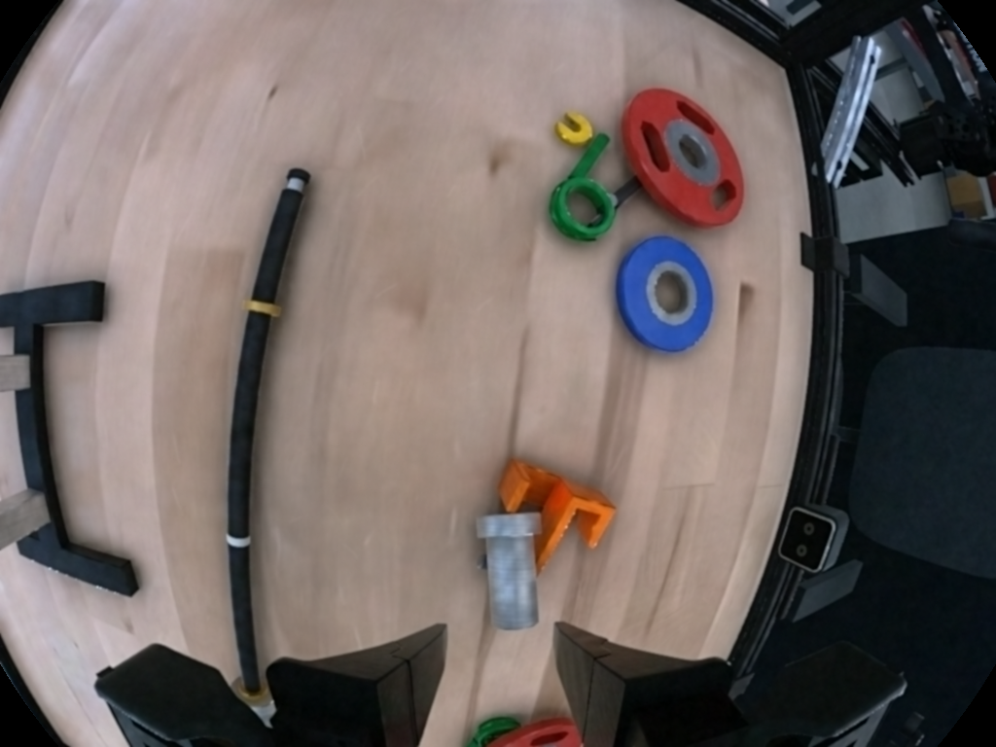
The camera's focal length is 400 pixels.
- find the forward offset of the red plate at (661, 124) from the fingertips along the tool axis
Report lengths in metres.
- Estimated 0.034 metres.
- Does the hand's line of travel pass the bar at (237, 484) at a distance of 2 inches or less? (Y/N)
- N
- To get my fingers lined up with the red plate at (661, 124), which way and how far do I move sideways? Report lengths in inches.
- From here, 3.7 inches right.
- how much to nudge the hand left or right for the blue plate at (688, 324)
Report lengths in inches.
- Just about 4.1 inches right.
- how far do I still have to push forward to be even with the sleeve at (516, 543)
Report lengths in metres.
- Close to 0.031 metres.
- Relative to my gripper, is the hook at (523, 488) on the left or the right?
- Going by the photo, right.
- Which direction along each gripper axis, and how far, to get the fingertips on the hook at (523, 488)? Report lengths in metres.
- Move 0.010 metres right, 0.054 metres up and 0.031 metres forward.
